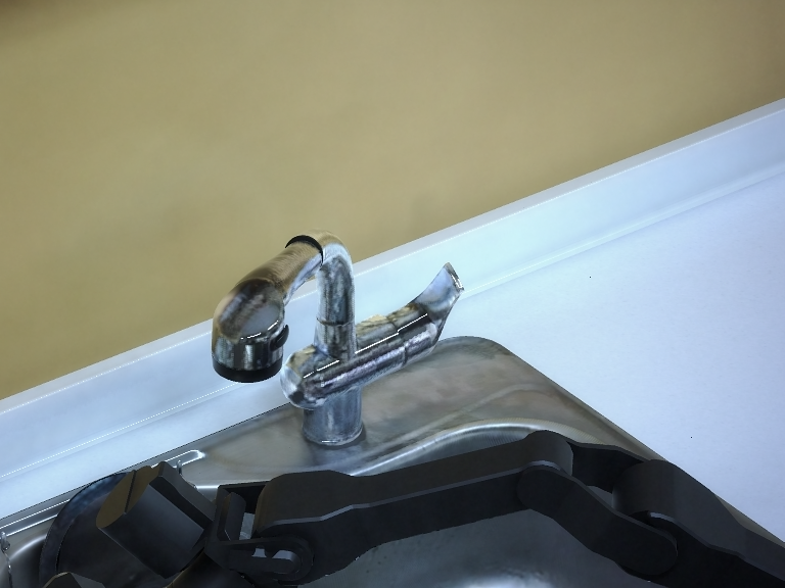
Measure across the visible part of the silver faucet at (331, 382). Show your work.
Physical span ≈ 11.5 cm
Endpoints: (302, 430), (374, 314)
Apparent span = √((374 − 302)² + (430 − 314)²) = 137 px
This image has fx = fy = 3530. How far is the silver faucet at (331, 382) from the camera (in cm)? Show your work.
Distance from the camera = focal length × physical span ÷ apparent span = 3530 × 11.5 ÷ 137 = 296.3 cm
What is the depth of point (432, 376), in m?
3.040
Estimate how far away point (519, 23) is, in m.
3.065
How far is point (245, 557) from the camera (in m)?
2.451
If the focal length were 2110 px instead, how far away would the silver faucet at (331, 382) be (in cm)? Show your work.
Distance from the camera = focal length × physical span ÷ apparent span = 2110 × 11.5 ÷ 137 = 177.1 cm
